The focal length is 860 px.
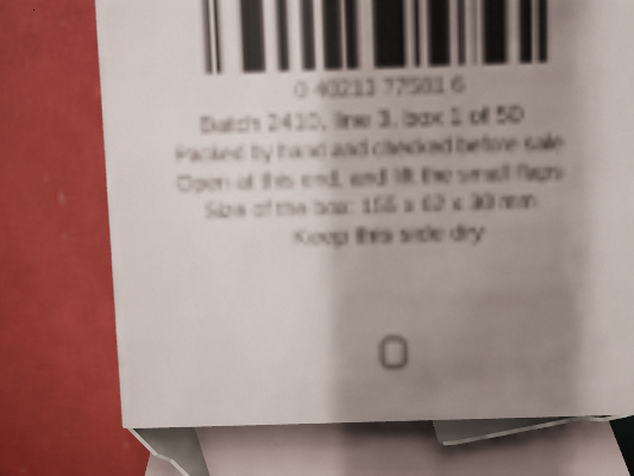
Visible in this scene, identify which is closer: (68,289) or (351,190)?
(351,190)

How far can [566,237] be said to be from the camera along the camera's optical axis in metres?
0.098

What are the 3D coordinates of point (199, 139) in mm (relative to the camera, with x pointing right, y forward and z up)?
(-13, 98, 11)

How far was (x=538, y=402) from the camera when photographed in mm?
100

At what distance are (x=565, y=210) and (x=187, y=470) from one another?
0.182 ft

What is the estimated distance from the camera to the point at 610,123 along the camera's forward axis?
0.315 ft

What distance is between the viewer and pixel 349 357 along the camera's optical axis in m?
0.100

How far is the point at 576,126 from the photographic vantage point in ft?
0.316

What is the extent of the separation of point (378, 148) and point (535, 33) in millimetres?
21

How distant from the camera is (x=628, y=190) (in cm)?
9.7

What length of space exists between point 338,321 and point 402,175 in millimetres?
18

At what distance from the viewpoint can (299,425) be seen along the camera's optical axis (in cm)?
11.8

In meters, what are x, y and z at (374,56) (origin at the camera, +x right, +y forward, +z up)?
(0.006, 0.096, 0.020)

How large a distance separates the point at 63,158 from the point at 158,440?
12.6cm

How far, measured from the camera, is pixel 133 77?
0.097 m

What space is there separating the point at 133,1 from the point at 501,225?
0.159 feet

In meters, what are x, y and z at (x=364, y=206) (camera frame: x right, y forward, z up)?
(0.005, 0.098, 0.004)

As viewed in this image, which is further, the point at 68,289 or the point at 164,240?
the point at 68,289

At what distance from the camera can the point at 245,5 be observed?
0.315ft
